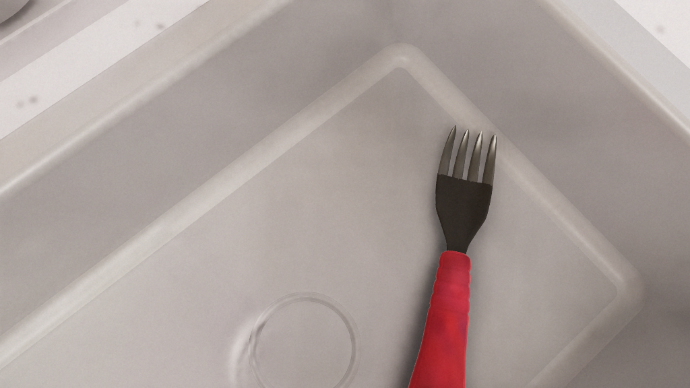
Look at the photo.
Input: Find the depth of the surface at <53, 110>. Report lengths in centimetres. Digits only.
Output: 15.2
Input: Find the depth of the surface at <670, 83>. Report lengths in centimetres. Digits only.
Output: 16.2
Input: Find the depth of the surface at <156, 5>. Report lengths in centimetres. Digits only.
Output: 16.5
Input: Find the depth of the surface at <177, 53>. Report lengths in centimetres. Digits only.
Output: 15.9
